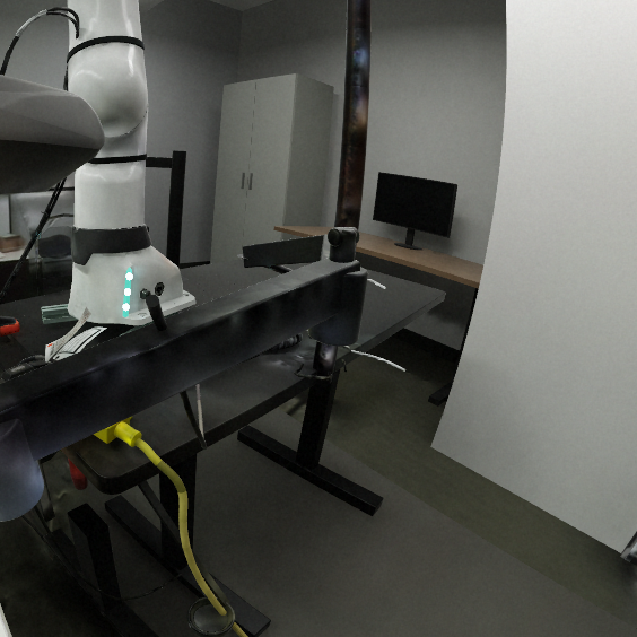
nearest pick (the point at (461, 585), the point at (72, 529)): point at (72, 529)
the point at (548, 594) vs the point at (516, 147) farther: point at (516, 147)
camera depth of the point at (73, 506) (cm): 112.8
depth to the point at (400, 289) (cm): 124.9
the point at (107, 364) depth (cm): 12.7
the point at (461, 585) distance from the point at (72, 529) (cm): 117.2
